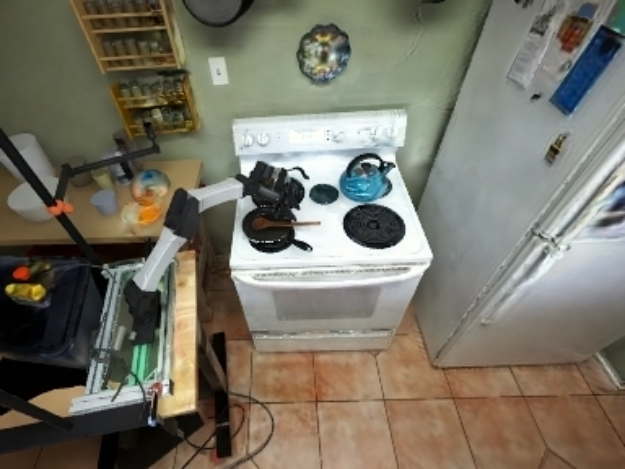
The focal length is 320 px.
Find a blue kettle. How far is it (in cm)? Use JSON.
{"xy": [347, 181], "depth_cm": 136.2}
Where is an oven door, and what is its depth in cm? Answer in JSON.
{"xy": [261, 293], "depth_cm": 138.7}
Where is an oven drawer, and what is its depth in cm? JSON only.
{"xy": [326, 339], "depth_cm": 174.7}
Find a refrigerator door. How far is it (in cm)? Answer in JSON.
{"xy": [603, 290], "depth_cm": 115.9}
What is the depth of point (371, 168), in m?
1.353
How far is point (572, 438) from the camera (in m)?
1.533
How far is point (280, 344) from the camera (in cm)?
179.8
